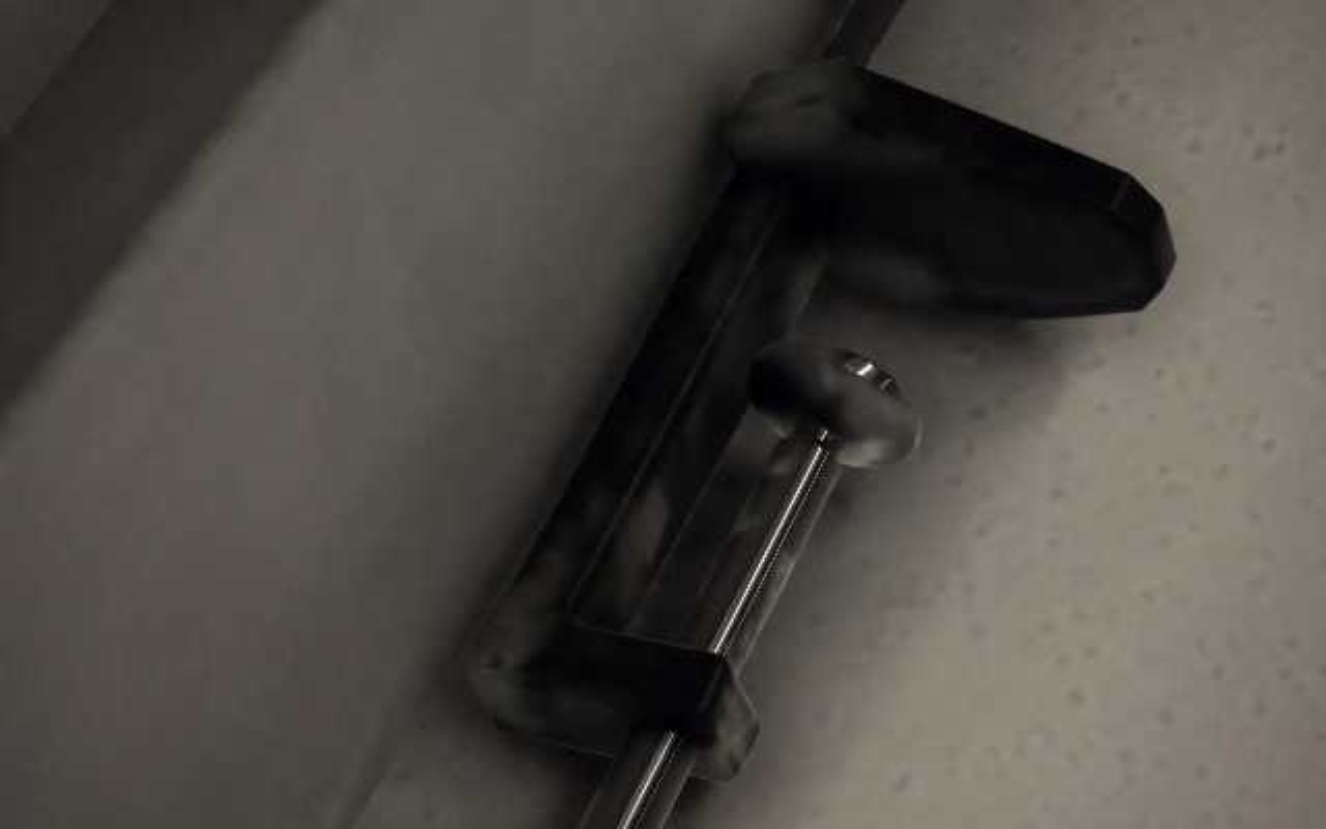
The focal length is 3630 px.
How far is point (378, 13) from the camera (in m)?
0.341
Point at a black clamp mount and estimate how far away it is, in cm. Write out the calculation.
Pixel: (825, 131)
Edge pixels: (491, 717), (1010, 124)
Span in the image = √((1010 − 491)² + (717 − 124)²) = 788 px
Actual span ≈ 8.9 cm
Depth = focal length × actual span ÷ span in the image = 3630 × 8.9 ÷ 788 = 41.0 cm
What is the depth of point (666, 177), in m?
0.421
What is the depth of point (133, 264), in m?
0.314
